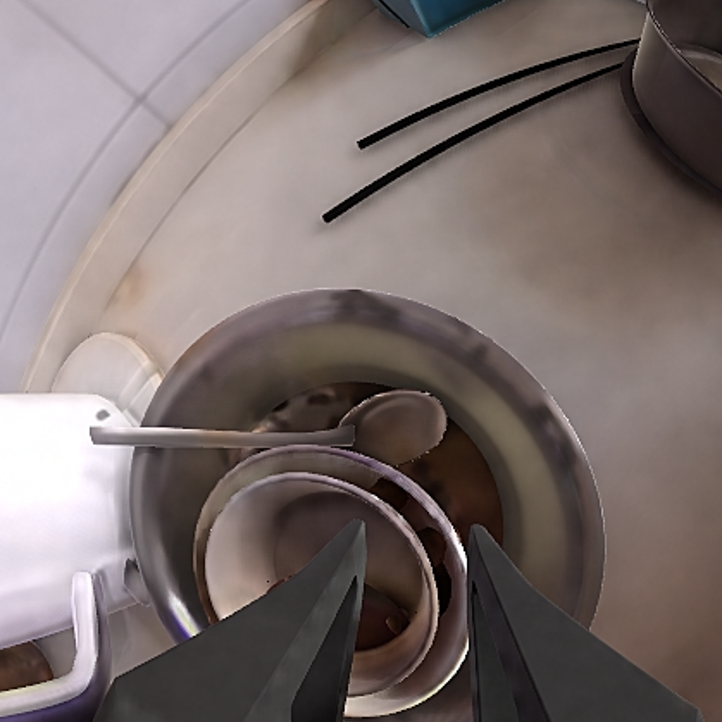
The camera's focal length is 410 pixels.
The arm's lateral step to align the jaws with the black chopstick seen at (450, 102) is 1.4 centimetres right.
The camera sees the steel spoon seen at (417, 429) at a depth of 20.1 centimetres.
To grasp the cup seen at (240, 571), the jaws have to slide left.
For a straight-on approach to the dark grey saucepan seen at (715, 118), shift the end effector 14.6 centimetres right and 14.7 centimetres up.
For pointing at the cup seen at (240, 571), the required shift in the wrist image is down.
The up/down offset of the black chopstick seen at (450, 102) from the tool axis, in the gripper frame, is 15.9 centimetres up.
When the spot at (83, 536) and the spot at (254, 500) are compared by distance to the fingertips, the closer is the spot at (254, 500).
The forward offset of the dark grey saucepan seen at (715, 118) from the gripper's fingertips along the gripper's axis is 10.1 centimetres.
